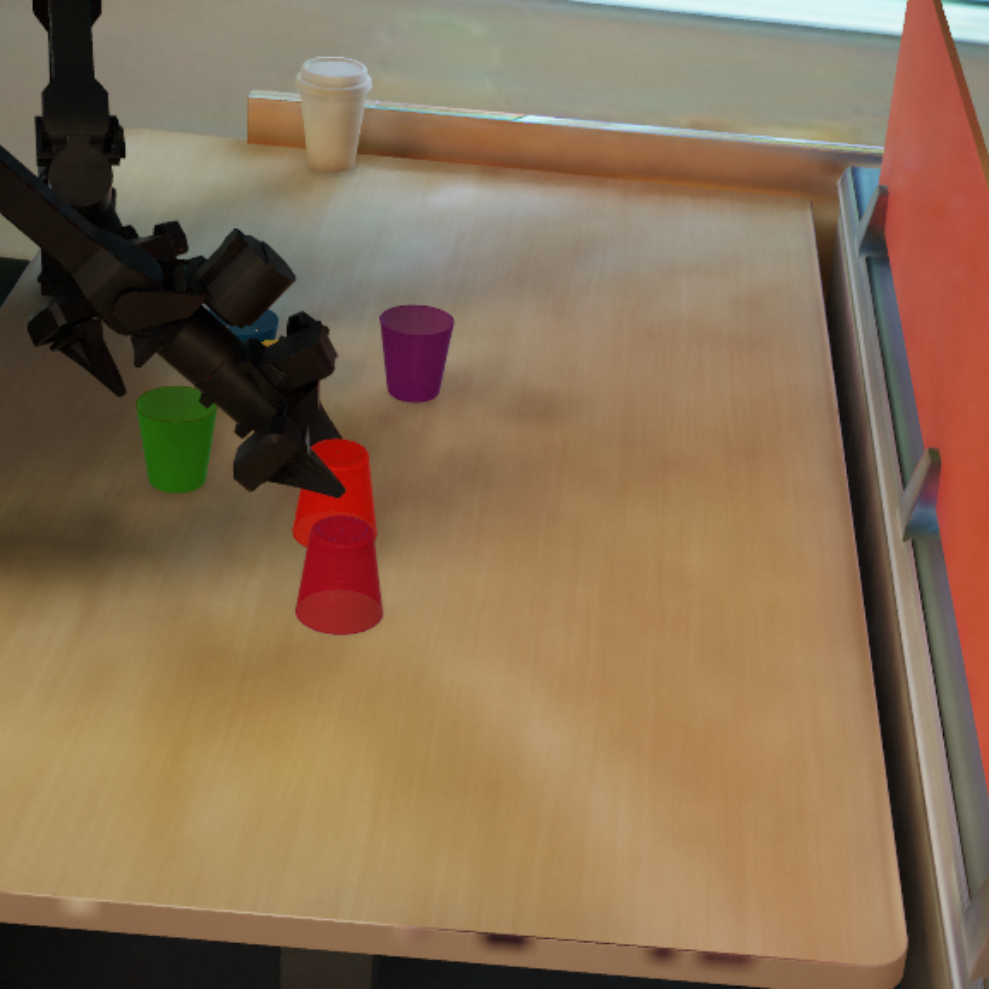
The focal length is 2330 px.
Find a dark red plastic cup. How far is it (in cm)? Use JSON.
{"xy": [327, 593], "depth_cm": 198.3}
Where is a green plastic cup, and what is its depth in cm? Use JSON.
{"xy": [182, 464], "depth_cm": 217.6}
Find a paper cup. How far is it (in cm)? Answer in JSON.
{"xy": [339, 146], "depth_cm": 295.3}
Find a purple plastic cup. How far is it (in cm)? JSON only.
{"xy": [414, 333], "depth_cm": 242.6}
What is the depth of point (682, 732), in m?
1.898
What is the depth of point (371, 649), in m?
1.979
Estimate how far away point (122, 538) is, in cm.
211.9
